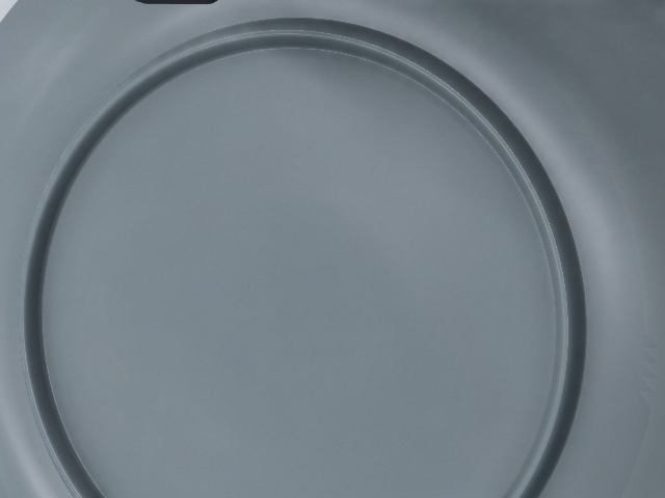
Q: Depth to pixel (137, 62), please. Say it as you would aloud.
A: Four hundred one millimetres.
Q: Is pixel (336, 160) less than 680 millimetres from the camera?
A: Yes.
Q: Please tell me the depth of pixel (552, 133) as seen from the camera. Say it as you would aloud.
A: Three hundred seventy-four millimetres.
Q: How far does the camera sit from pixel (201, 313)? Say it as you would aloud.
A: Three hundred ninety-seven millimetres.
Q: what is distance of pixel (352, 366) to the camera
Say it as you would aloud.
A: Three hundred eighty-seven millimetres.
